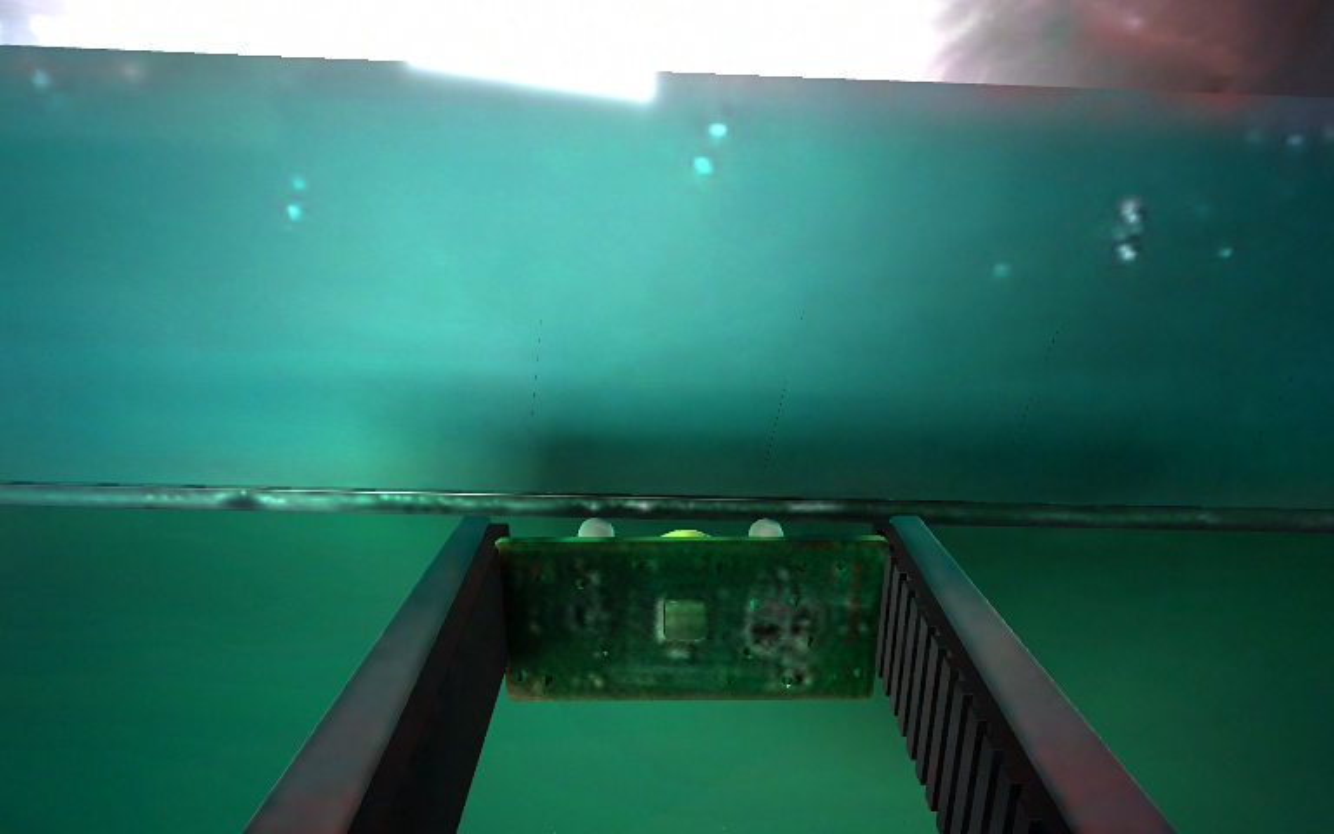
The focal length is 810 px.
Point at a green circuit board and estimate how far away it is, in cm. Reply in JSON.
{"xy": [685, 596], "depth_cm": 12.0}
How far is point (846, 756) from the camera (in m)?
0.215
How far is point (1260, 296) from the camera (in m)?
0.154
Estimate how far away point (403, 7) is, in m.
0.131
